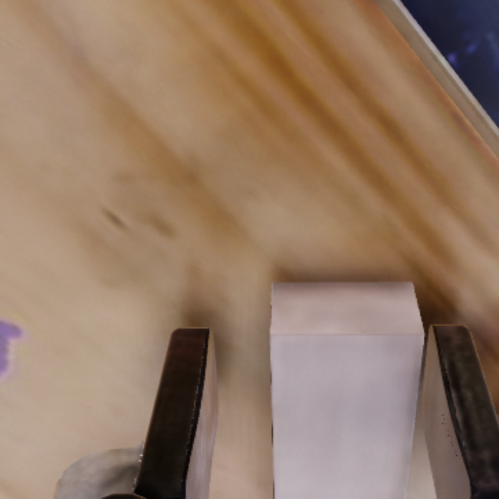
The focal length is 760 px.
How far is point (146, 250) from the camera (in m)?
0.130
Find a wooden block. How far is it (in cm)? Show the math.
Pixel: (349, 405)
Endpoints: (272, 390), (418, 390)
Size in the image = 418 - 272 = 146 px
Physical size: about 2.4 cm
Distance = focal length * physical size / size in the image = 760 * 2.4 / 146 = 12.5 cm
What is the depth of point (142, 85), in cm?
11.5
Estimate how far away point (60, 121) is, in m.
0.118
